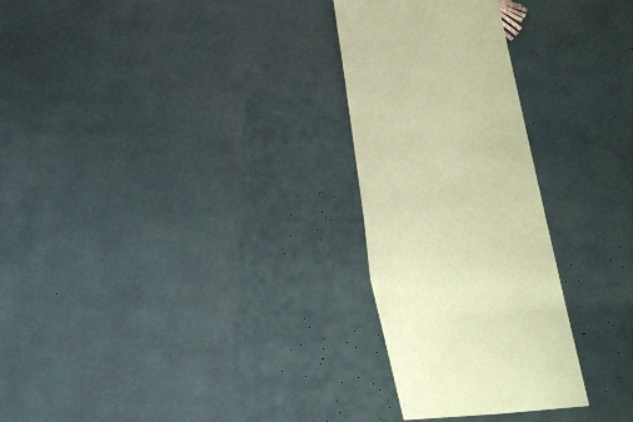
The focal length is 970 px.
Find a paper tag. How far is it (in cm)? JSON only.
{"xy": [439, 319], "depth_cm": 34.7}
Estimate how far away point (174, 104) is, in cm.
38.8
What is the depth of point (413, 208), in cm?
36.6
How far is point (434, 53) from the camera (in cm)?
39.5
